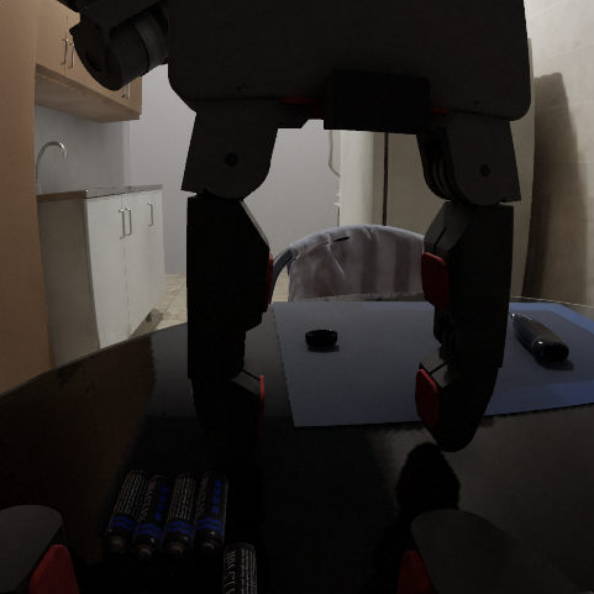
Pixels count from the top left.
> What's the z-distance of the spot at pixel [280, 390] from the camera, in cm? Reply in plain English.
The depth of the spot at pixel [280, 390] is 33.2 cm.
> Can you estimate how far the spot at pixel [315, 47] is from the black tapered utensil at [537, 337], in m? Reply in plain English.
Straight-line distance, the black tapered utensil at [537, 337] to the spot at pixel [315, 47]: 0.358 m.
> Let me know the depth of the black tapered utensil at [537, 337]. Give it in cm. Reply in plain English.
The estimated depth of the black tapered utensil at [537, 337] from the camera is 39.7 cm.
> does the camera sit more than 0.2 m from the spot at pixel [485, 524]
Nope
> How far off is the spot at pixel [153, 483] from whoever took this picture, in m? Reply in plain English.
The range from the camera to the spot at pixel [153, 483] is 0.197 m.
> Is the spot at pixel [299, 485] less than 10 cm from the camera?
Nope
